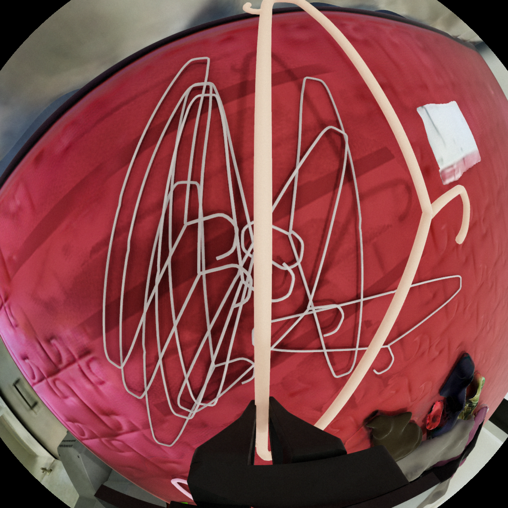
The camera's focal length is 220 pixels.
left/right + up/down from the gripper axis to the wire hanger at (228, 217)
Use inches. left: 1.1 in; up: 5.2 in
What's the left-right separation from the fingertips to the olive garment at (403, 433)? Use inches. right: 11.8 in
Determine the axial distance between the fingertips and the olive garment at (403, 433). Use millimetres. around 132 mm
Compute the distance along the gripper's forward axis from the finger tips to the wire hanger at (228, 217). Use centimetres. around 5.5 cm
